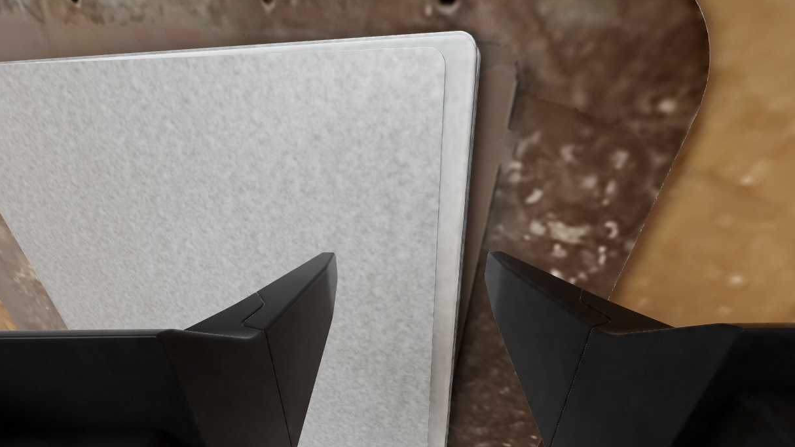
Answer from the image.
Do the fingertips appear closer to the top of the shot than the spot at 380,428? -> Yes.
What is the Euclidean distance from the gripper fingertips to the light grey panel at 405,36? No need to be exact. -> Approximately 3 in.
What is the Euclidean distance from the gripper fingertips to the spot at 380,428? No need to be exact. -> Approximately 5 in.
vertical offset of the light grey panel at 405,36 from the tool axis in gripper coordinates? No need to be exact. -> 3 in up.
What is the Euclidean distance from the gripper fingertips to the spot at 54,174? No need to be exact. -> Approximately 9 in.
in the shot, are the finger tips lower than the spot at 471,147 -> Yes.
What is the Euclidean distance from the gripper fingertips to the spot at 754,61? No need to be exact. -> Approximately 5 in.
